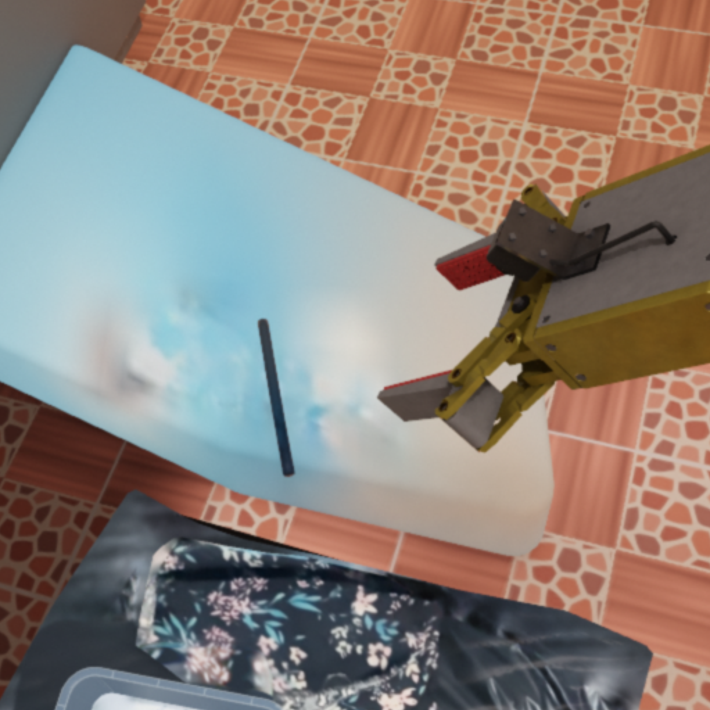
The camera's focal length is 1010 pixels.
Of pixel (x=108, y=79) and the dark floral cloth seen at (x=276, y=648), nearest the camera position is the dark floral cloth seen at (x=276, y=648).
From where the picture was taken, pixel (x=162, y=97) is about 1.62 m away.
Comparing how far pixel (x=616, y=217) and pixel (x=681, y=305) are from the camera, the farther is pixel (x=616, y=217).
